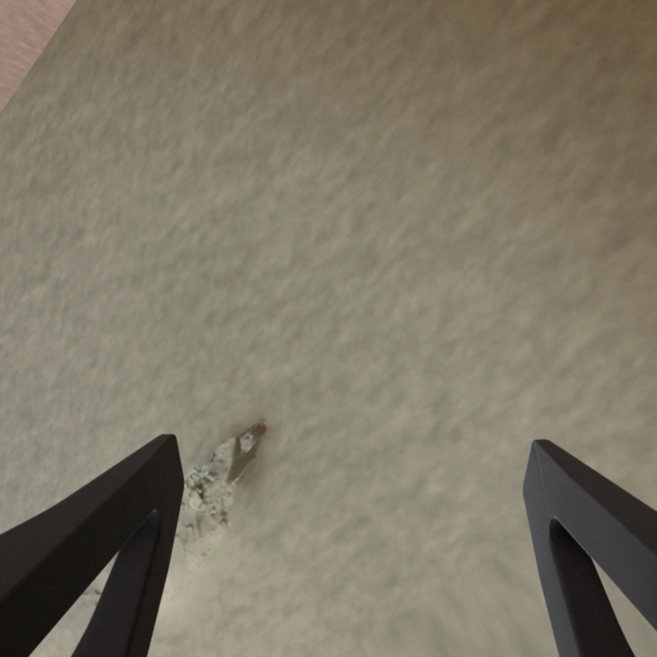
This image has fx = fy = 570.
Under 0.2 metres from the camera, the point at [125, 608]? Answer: Yep
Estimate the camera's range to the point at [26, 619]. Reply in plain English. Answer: The depth at the point at [26, 619] is 0.064 metres.
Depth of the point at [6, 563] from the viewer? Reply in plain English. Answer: The image puts the point at [6, 563] at a depth of 0.066 metres.
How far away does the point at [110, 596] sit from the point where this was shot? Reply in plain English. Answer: The point at [110, 596] appears at a camera distance of 0.097 metres.
